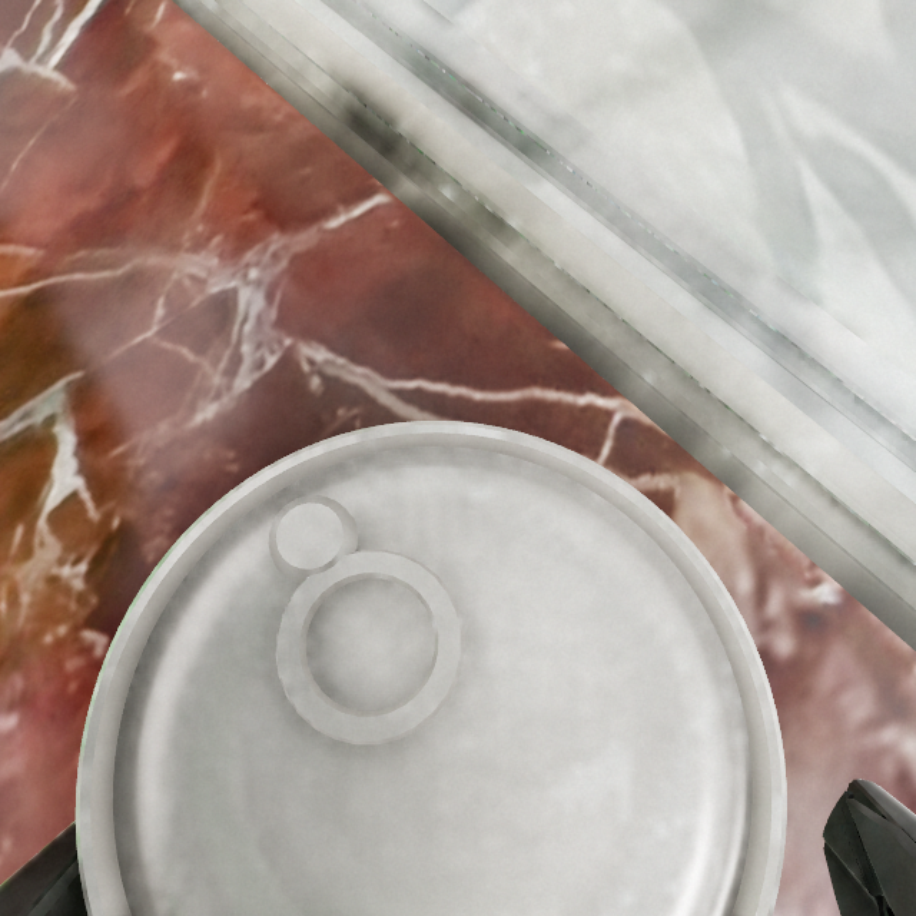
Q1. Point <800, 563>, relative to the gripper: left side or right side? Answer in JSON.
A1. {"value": "right"}

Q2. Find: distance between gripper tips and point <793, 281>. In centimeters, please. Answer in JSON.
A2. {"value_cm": 17.9}

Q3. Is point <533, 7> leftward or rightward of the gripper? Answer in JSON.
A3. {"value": "right"}

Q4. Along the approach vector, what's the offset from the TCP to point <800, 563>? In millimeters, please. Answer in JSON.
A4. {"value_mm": 53}

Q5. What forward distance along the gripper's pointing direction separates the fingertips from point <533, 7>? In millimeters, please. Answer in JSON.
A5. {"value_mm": 185}

